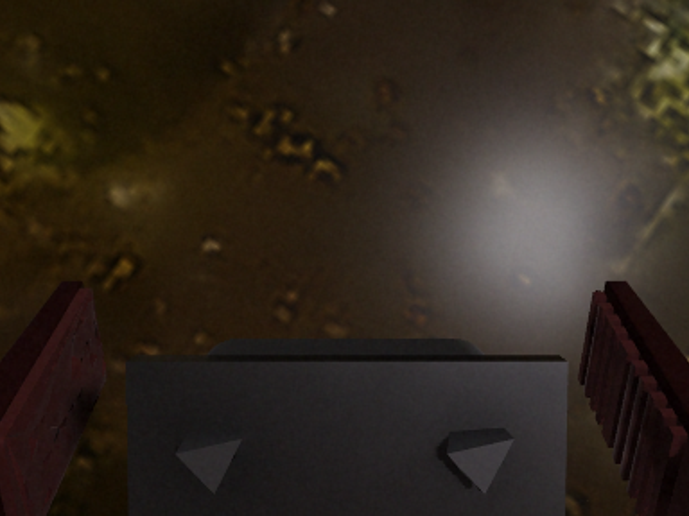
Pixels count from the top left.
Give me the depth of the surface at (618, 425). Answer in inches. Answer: Depth: 5.2 inches.
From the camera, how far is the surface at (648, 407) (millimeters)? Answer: Estimated at 118 millimeters.
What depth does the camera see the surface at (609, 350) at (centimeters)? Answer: About 13.6 centimeters from the camera.
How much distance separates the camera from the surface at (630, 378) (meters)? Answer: Estimated at 0.126 meters.
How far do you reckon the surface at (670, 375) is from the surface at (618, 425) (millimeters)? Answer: approx 16 millimeters
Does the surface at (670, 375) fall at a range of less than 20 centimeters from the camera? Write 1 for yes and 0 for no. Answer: 1
